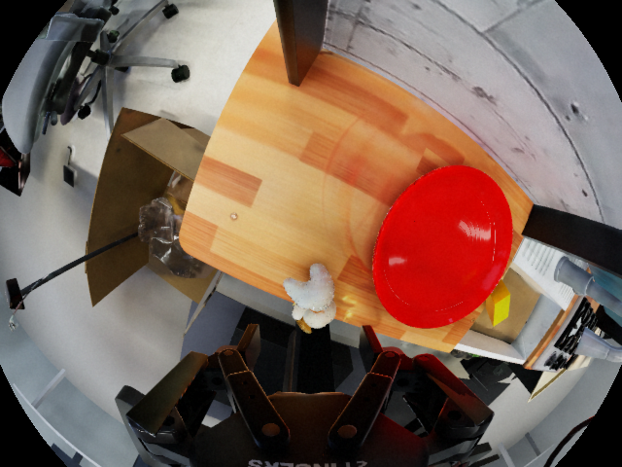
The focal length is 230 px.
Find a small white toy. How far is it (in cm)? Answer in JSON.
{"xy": [320, 295], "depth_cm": 19.6}
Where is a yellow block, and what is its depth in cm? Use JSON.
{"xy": [499, 310], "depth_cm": 21.0}
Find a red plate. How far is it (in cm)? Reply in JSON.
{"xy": [419, 237], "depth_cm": 21.8}
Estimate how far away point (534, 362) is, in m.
0.305
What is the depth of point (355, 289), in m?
0.238
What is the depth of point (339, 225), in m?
0.220
